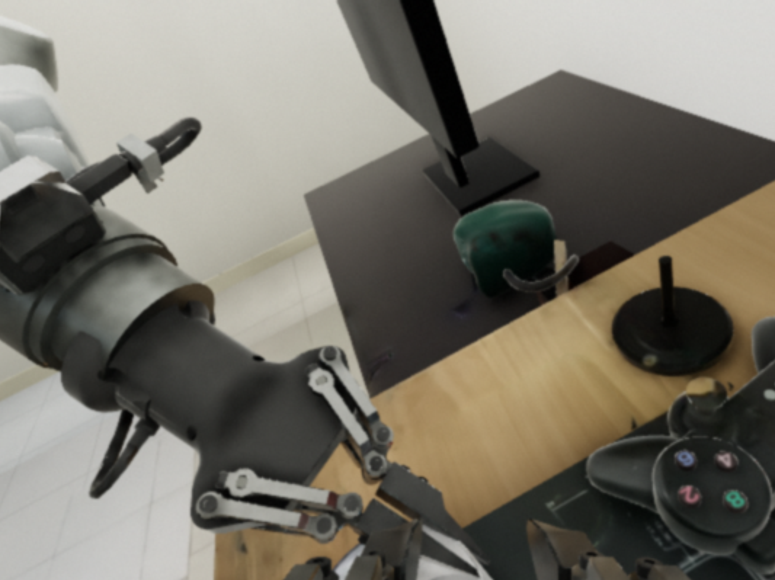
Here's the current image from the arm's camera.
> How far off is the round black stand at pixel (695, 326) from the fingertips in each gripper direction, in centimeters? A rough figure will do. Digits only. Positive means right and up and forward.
[16, 8, 15]
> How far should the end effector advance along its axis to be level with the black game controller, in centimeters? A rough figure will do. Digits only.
6
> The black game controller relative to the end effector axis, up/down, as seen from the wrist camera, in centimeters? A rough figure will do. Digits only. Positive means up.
3
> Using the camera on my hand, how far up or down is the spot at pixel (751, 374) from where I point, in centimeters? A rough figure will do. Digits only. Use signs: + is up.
5
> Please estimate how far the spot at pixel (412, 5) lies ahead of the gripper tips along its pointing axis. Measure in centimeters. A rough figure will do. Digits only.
22
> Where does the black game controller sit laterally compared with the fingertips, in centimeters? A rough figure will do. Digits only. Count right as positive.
15
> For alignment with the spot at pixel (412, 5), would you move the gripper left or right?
left
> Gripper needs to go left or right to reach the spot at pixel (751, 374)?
right
